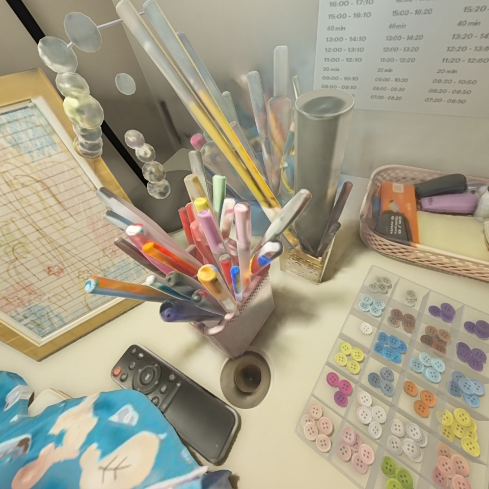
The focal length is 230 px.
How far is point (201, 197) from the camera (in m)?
0.146
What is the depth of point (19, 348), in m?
0.240
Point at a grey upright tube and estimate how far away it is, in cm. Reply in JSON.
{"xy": [330, 124], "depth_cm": 14.1}
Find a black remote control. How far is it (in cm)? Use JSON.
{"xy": [154, 374], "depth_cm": 22.5}
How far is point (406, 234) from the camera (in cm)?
27.7
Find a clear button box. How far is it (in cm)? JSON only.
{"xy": [441, 361], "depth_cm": 20.5}
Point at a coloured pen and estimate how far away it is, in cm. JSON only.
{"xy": [122, 222], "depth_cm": 16.9}
